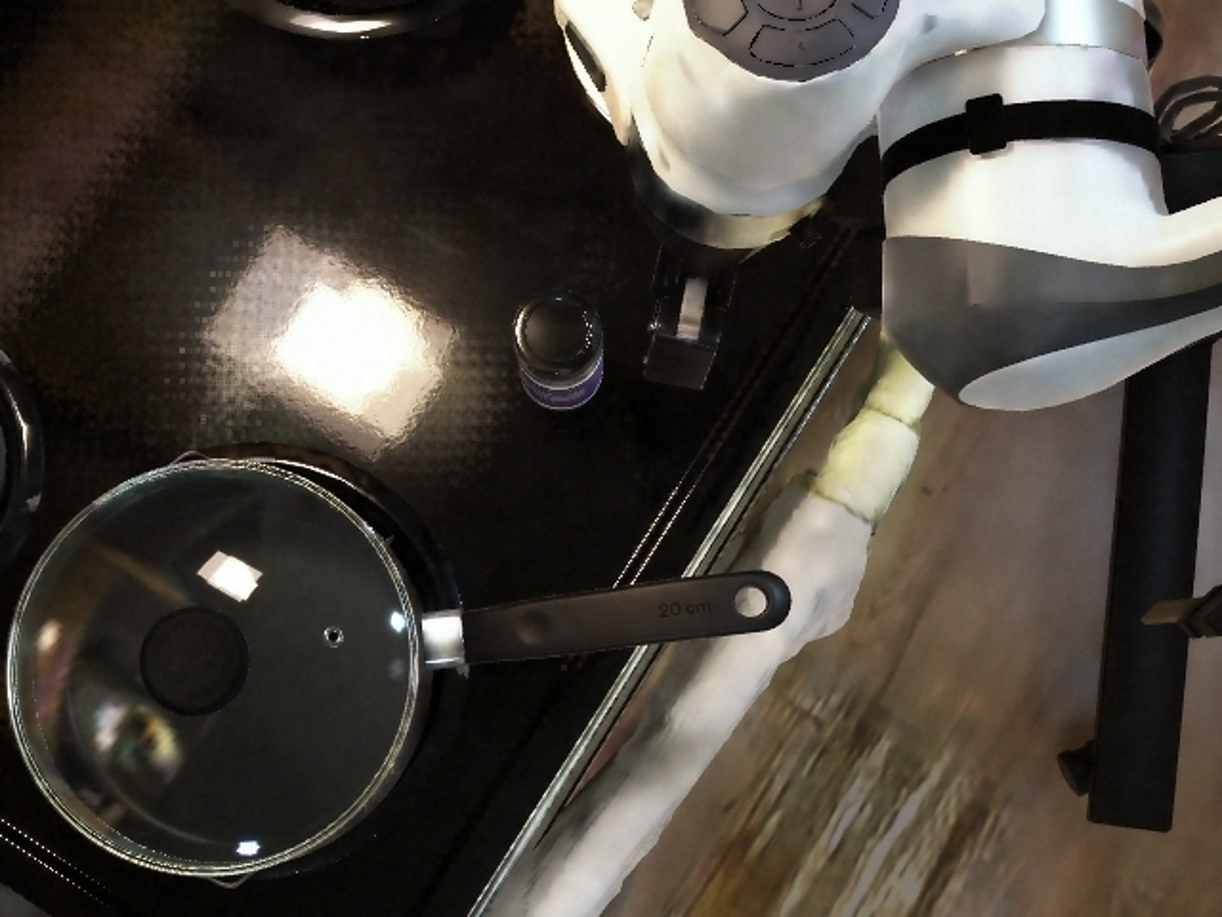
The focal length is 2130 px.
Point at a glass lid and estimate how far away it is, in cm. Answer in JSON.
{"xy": [197, 746], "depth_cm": 102.8}
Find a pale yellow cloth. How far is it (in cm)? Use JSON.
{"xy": [883, 455], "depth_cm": 123.0}
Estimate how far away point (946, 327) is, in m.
0.72
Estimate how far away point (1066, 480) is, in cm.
208.8
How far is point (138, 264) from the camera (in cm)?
119.2
